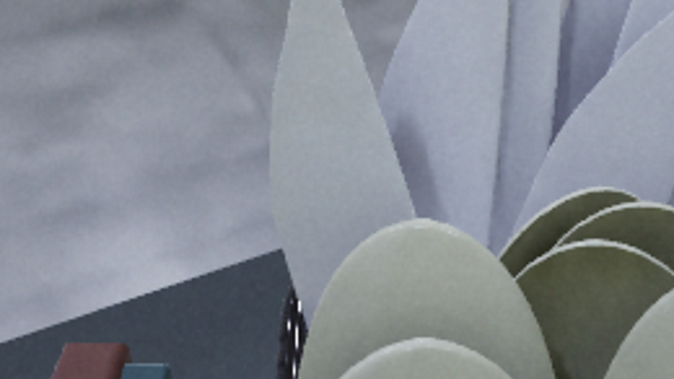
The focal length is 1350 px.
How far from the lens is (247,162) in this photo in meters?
1.895

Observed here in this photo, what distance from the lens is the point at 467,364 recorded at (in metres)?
0.138

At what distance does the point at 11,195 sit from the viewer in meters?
1.869

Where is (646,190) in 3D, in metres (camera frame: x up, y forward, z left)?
(0.000, 0.202, -0.047)

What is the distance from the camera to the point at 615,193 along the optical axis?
0.163m

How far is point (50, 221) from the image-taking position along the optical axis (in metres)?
1.822

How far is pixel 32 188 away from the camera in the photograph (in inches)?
73.97

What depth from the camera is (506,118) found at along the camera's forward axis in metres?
0.210

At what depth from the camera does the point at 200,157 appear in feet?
6.265

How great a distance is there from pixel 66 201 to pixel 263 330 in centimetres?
149.7

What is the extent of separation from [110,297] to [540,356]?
1.581 metres

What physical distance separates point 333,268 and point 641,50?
5.5 centimetres

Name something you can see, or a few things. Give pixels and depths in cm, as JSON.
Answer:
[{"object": "white plastic knife", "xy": [338, 164], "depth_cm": 19.1}]

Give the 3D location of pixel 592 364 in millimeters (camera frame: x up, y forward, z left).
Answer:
(-23, 172, -33)
